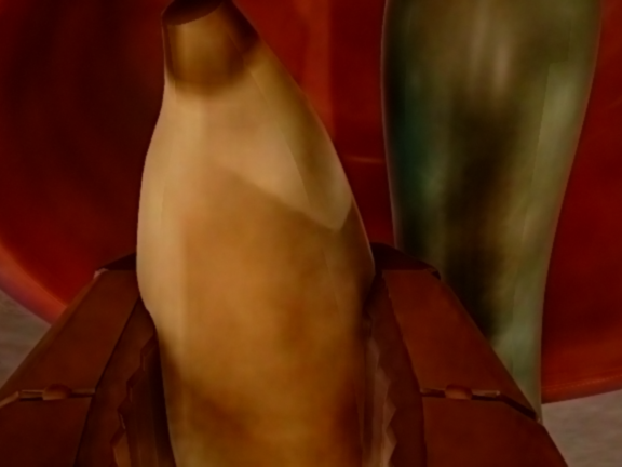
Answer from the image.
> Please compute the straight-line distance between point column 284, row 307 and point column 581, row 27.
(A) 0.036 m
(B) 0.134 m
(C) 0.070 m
(C)
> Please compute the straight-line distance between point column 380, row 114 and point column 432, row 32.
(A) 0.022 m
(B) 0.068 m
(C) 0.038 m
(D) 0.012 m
(B)
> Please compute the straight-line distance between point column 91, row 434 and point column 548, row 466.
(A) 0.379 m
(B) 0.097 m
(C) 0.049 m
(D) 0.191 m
(C)
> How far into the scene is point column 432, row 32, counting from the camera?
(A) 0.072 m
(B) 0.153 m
(B)
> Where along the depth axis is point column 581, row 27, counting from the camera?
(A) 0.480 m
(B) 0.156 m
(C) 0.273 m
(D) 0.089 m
(B)
